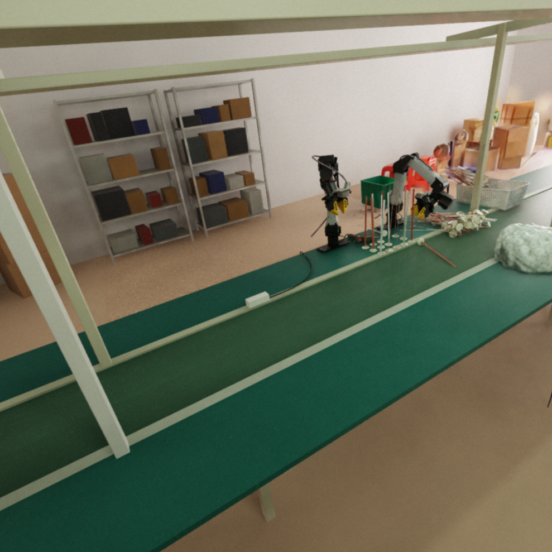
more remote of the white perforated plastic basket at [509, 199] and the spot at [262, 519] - The white perforated plastic basket at [509, 199]
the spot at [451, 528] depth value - 1.3 m
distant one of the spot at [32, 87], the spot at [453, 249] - The spot at [453, 249]
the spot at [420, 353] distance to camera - 1.2 m
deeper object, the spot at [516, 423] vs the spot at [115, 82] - The spot at [516, 423]
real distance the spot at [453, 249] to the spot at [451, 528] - 1.2 m
